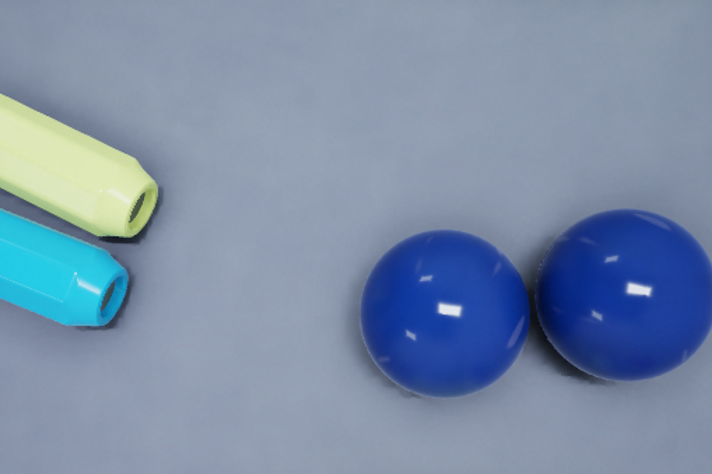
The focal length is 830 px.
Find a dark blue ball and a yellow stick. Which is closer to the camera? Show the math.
Dark blue ball: pixel (438, 323), depth ≈ 15.2 cm
Yellow stick: pixel (116, 200), depth ≈ 17.7 cm
Depths: 15.2 < 17.7
Closer to the camera: dark blue ball
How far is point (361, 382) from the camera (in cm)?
18.8
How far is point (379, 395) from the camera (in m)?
0.187
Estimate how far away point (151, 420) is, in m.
0.193
